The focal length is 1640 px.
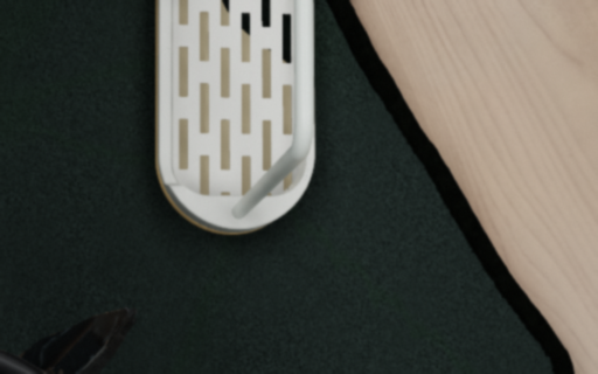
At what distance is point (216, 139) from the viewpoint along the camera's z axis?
2.287 ft

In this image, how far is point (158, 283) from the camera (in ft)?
2.291

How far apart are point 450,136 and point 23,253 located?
19.6 cm

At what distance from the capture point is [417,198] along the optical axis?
721mm

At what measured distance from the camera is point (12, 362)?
15.02 inches

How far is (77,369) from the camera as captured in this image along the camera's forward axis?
1.514 ft

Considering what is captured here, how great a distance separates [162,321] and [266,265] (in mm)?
51

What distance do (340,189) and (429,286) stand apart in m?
0.058

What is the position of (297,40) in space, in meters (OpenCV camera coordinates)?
(-0.001, -0.047, 0.530)

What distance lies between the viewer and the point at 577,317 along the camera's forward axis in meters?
0.736

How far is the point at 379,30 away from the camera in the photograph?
28.91 inches

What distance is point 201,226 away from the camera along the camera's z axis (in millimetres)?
698

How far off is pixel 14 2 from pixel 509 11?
0.223 m

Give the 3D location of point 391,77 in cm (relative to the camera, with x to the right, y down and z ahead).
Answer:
(4.1, -4.8, 72.1)

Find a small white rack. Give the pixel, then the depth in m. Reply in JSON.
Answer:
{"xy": [207, 102], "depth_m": 0.710}
